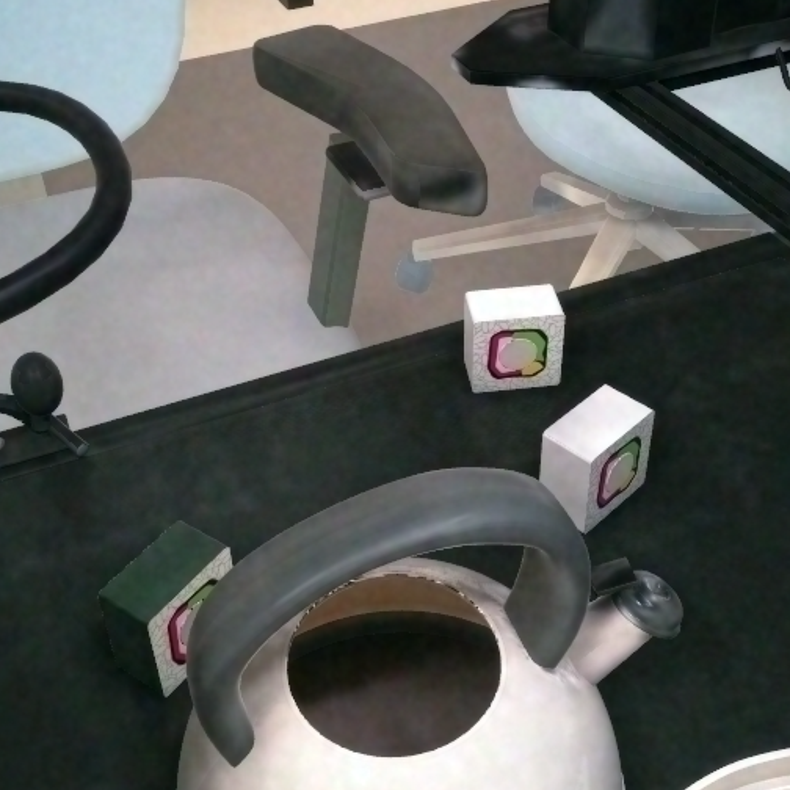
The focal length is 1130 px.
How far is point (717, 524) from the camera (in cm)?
40.4
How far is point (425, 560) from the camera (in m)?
0.319
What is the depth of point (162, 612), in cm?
33.6
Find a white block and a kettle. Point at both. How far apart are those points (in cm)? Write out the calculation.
White block: pixel (503, 344), depth ≈ 45.2 cm
Kettle: pixel (475, 717), depth ≈ 34.1 cm
Gap across the image ≈ 11.2 cm
Depth gap = 45.2 − 34.1 = 11.1 cm
Distance = √(gap across the image² + depth gap²) = √(11.2² + 11.1²) = 15.8 cm
